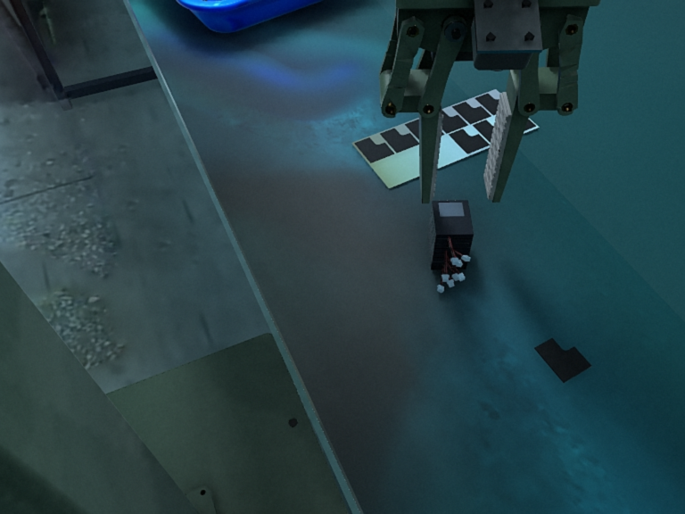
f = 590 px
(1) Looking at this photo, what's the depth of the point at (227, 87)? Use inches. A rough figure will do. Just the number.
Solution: 22
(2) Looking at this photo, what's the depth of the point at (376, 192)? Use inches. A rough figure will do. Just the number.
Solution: 18
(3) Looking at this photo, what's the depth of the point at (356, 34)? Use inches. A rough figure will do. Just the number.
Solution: 24
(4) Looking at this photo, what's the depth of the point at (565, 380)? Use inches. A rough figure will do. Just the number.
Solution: 14
